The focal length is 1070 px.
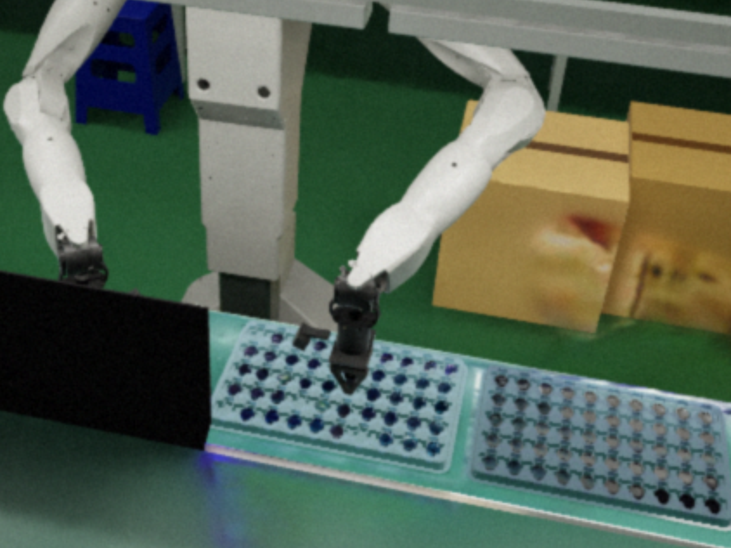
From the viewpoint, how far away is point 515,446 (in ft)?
6.11

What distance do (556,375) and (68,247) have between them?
3.028 feet

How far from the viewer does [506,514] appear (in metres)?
1.73

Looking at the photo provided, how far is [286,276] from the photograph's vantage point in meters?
2.75

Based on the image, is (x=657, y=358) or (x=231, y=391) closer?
(x=231, y=391)

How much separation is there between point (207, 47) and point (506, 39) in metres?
0.73

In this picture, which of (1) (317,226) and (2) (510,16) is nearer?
(2) (510,16)

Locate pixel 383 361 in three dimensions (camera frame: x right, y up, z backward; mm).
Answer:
(34, -164, -2011)

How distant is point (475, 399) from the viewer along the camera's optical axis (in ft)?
6.44

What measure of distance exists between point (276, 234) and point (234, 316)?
0.945ft

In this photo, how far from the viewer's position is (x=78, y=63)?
6.934 feet

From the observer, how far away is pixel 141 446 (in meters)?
1.78

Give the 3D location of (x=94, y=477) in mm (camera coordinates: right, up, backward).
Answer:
(-439, -330, -1721)

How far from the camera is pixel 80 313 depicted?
1654mm

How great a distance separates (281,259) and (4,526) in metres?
0.96

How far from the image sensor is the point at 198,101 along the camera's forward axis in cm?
209.9

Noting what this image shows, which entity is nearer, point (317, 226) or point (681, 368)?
point (681, 368)
